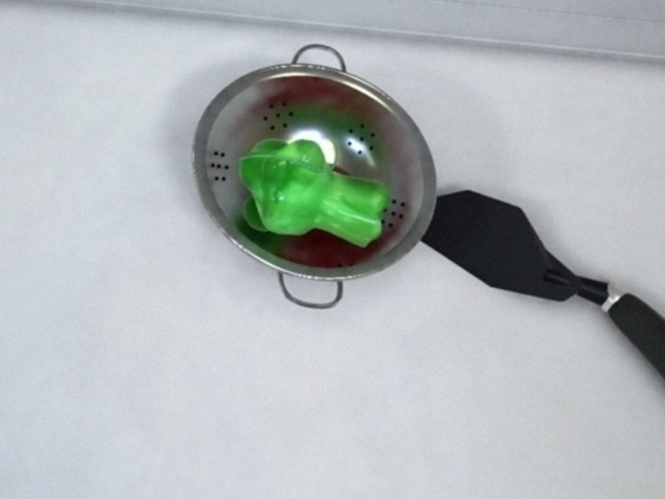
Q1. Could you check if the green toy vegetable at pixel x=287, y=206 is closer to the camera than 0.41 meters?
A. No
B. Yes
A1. B.

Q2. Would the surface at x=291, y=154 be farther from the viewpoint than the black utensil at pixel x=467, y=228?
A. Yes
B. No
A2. B.

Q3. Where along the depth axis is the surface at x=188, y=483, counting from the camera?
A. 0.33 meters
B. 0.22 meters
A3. A.

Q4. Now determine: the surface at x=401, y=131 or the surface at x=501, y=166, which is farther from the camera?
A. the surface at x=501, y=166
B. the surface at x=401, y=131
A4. A.

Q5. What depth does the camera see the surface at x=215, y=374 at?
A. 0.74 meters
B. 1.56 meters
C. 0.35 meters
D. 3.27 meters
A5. C.

